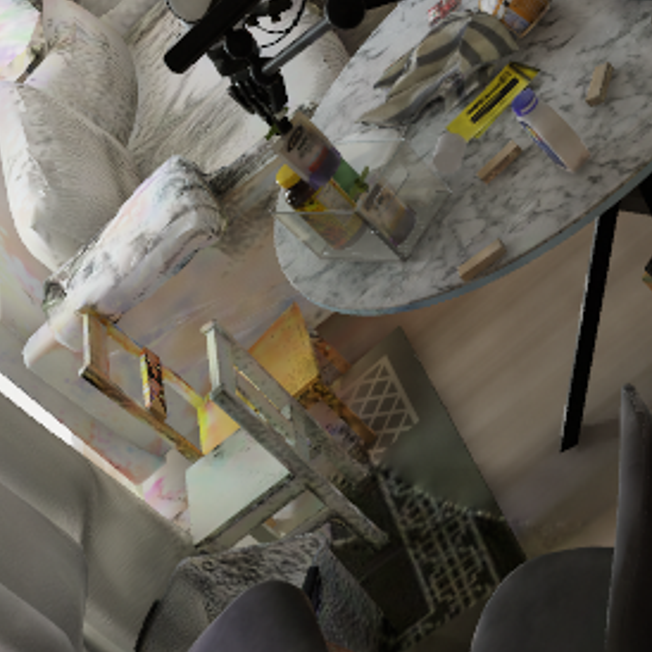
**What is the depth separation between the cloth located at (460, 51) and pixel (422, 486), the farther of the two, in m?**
0.7

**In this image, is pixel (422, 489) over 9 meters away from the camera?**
No

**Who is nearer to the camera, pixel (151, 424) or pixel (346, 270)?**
pixel (346, 270)

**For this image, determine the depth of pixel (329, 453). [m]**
3.8

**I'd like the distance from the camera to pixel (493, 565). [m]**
3.4

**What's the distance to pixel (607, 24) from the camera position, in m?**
2.9

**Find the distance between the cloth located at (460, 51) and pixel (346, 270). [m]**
0.4

